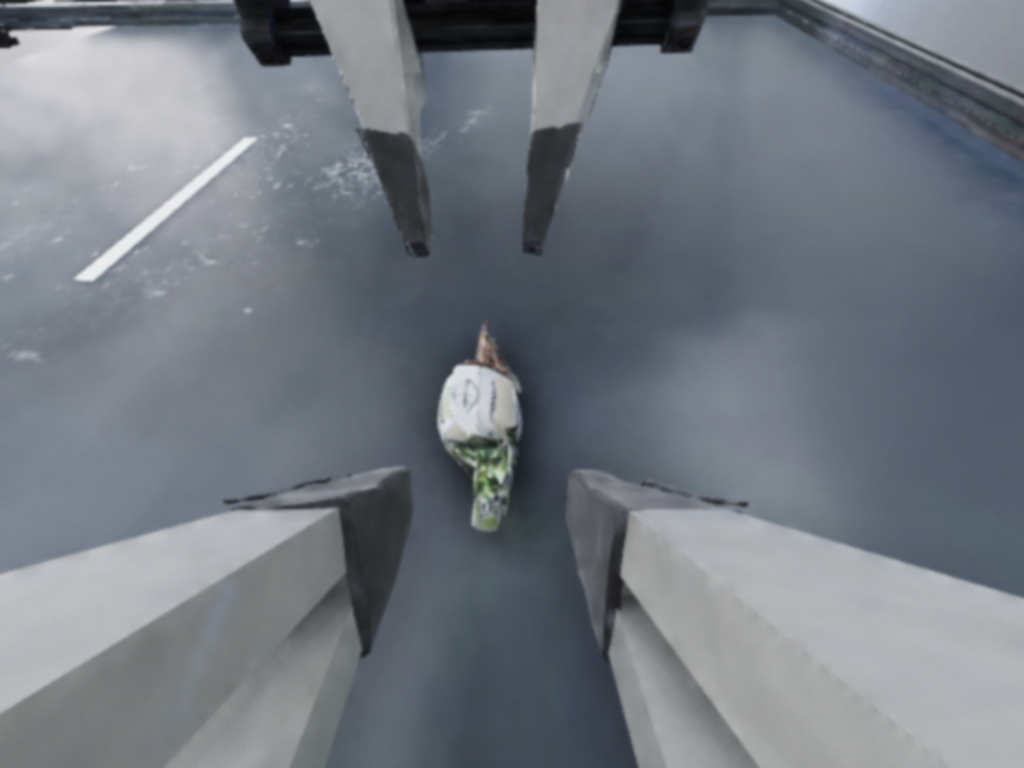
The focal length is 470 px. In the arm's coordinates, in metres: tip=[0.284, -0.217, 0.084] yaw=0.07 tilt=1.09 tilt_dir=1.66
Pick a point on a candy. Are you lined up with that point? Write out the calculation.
Candy: pixel (493, 492)
Spot straight below the gripper: (496, 601)
Error right in the picture ≈ 0.000 m
Error up in the picture ≈ 0.018 m
Picture right, in the arm's axes = (cos(yaw), sin(yaw)) = (cos(0.07), sin(0.07)) = (0.998, 0.070)
Picture up, in the arm's axes = (-sin(yaw), cos(yaw)) = (-0.070, 0.998)
Move = error right * picture right + error up * picture up = 0.000 * (0.998, 0.070) + 0.018 * (-0.070, 0.998) = (-0.001, 0.018) m
Goal = tip + move = (0.284, -0.217) + (-0.001, 0.018) = (0.283, -0.199) m
Distance to move = sqrt((-0.001)^2 + 0.018^2) = 0.018 m
Lined up (within 0.02 m)? 0.018 < 0.02, so yes
